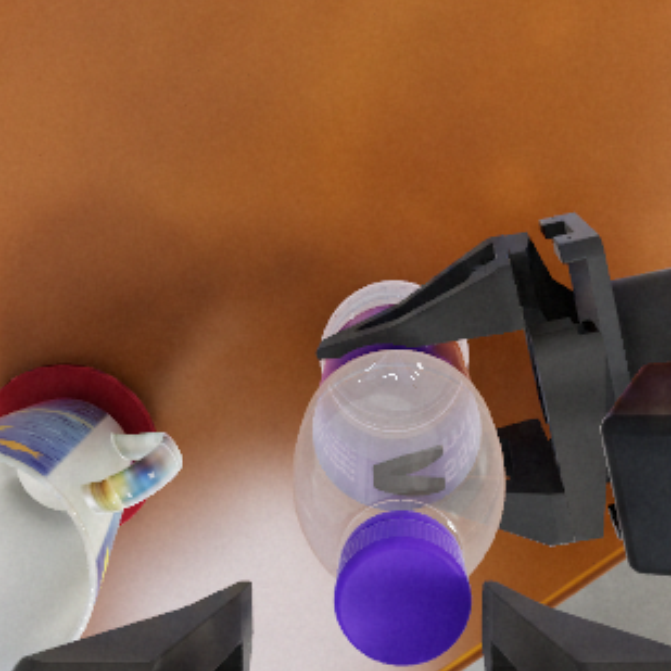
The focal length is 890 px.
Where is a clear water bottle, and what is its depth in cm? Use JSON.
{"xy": [357, 441], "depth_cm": 22.8}
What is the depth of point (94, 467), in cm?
35.1
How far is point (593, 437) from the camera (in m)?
0.285
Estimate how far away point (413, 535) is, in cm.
19.1
